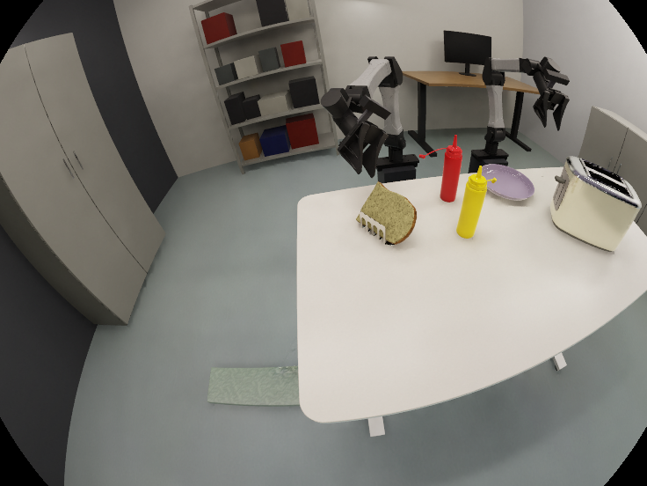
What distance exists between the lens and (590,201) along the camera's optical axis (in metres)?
0.367

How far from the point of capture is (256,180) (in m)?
2.350

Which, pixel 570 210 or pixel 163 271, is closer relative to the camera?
pixel 570 210

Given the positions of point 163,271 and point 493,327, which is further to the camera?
point 163,271

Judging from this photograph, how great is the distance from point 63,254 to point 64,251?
0.016 m

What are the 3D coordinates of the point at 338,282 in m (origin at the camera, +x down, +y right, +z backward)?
(0.079, 0.031, -0.513)

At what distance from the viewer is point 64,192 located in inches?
35.08

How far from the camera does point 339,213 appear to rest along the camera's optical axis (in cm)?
66.7

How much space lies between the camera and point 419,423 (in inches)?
31.17

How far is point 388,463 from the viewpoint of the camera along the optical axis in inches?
27.54

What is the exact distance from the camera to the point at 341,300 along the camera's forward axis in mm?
481

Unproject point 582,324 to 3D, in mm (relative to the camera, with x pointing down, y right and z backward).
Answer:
(169, 528, -309)

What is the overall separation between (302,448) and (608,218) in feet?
4.161

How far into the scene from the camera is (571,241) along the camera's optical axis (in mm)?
450

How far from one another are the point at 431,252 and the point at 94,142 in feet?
6.449

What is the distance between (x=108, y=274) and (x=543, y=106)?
2.268 m

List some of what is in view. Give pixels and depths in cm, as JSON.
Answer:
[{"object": "cream toaster", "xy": [575, 205], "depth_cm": 40.7}, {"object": "bread slice", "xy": [398, 217], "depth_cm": 53.7}, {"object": "yellow squeeze bottle", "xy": [476, 206], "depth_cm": 46.4}, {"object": "red squeeze bottle", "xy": [454, 168], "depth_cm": 55.5}]

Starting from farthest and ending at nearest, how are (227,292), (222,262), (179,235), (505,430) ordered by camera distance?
(179,235) → (222,262) → (227,292) → (505,430)
